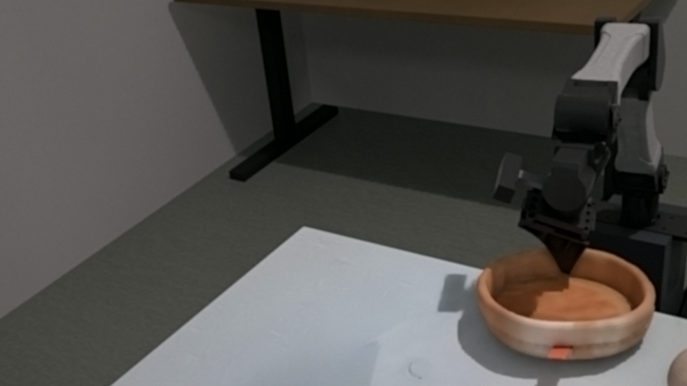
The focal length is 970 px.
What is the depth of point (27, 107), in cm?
299.9
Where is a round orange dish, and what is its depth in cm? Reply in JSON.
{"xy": [546, 304], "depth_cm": 137.2}
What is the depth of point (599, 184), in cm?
320.3
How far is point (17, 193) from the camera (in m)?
3.042
